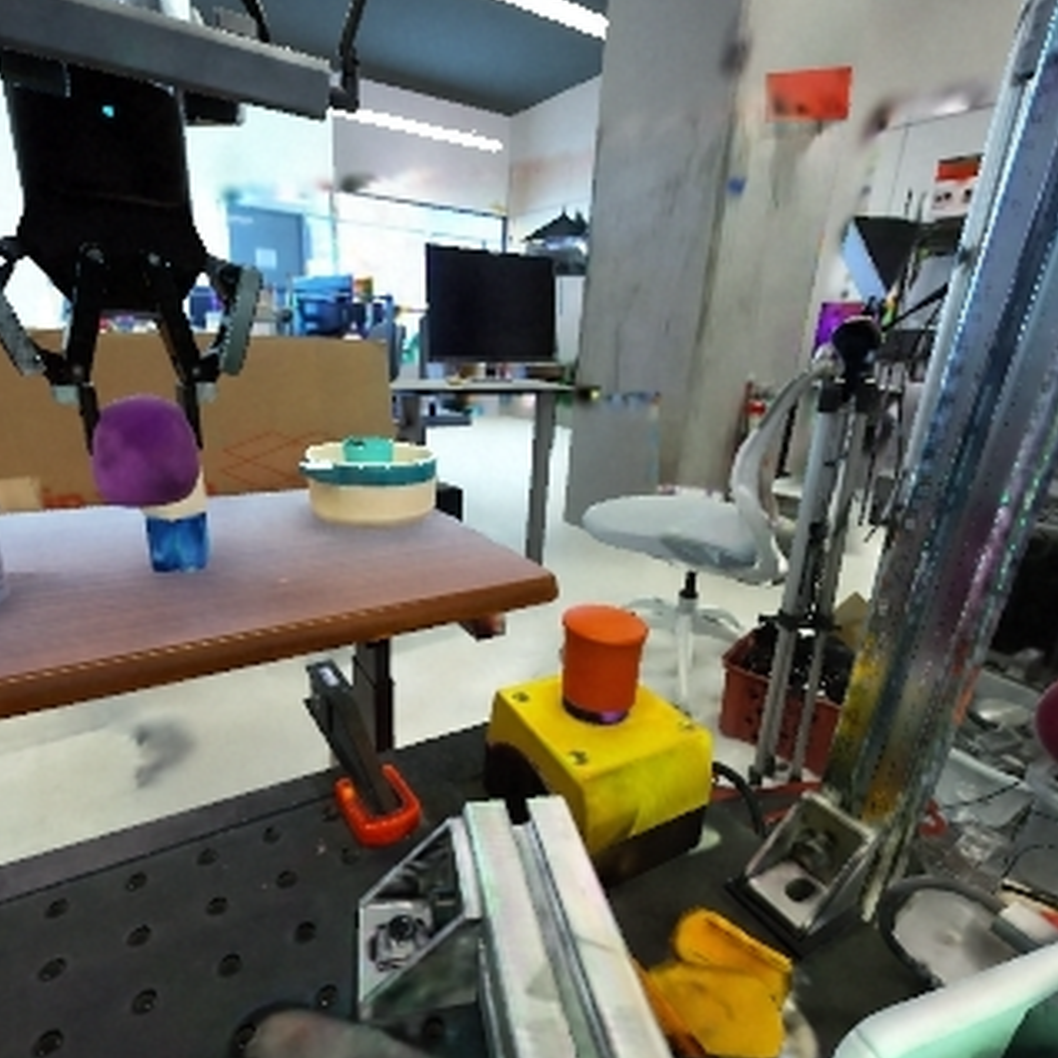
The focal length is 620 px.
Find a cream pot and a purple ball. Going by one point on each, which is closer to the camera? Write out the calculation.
Cream pot: at (341, 484), depth ≈ 53.7 cm
Purple ball: at (144, 427), depth ≈ 32.1 cm
Compare the depths: 32.1 < 53.7
Closer to the camera: purple ball
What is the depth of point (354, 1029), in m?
0.189
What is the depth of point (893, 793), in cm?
23.8
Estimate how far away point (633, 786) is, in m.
0.248
